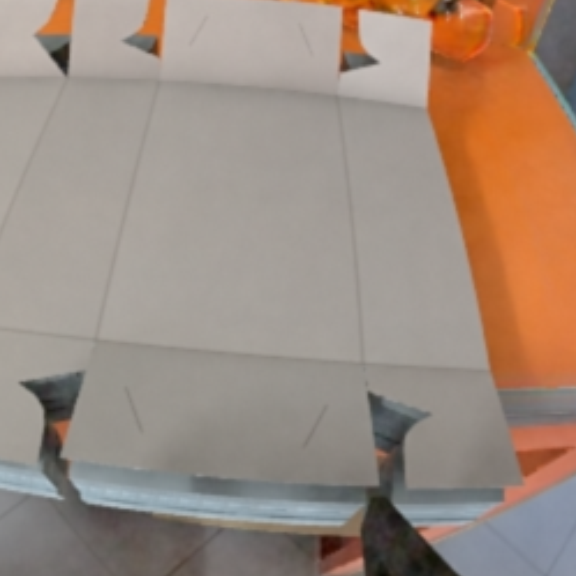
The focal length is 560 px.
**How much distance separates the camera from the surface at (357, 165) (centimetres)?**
28.2

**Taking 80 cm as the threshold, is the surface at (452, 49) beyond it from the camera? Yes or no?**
no

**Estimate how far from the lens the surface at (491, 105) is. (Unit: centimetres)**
40.8

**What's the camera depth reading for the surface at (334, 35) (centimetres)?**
30.7

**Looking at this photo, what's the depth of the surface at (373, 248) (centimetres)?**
25.2

